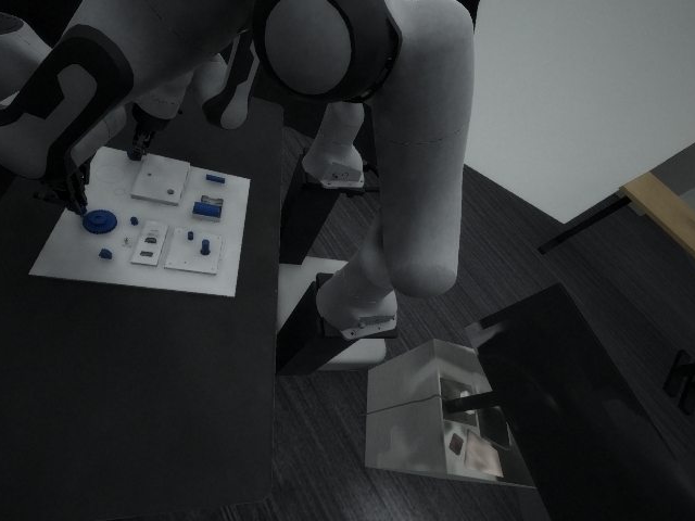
What's the front-to-back distance from the white board at pixel (133, 248) to the pale pinkish sheet at pixel (481, 462), relative to the camera, in centimetres?
=> Approximately 29.0 cm
What's the front-to-back distance from the large blue gear at pixel (110, 224) to the cabinet at pixel (387, 436), relative to the camera, in centimetres?
=> Approximately 56.1 cm
What's the front-to-back distance from point (260, 414) to point (436, 395), relative to the camera, in centimetres?
=> Approximately 40.5 cm
What's the front-to-back distance from point (409, 26) to point (414, 376), relative to the camera, in centimetres?
=> Approximately 87.7 cm
What's the front-to-back distance from point (177, 480) to the monitor at pixel (610, 433), relative to the camera, in centimetres?
=> Approximately 19.5 cm
Which is nearer in depth, point (403, 452) or point (306, 350)?
=> Point (306, 350)
How far are the cabinet at pixel (387, 436) and the white board at pixel (133, 248) from each other, in centimetres?
=> Approximately 110.6 cm
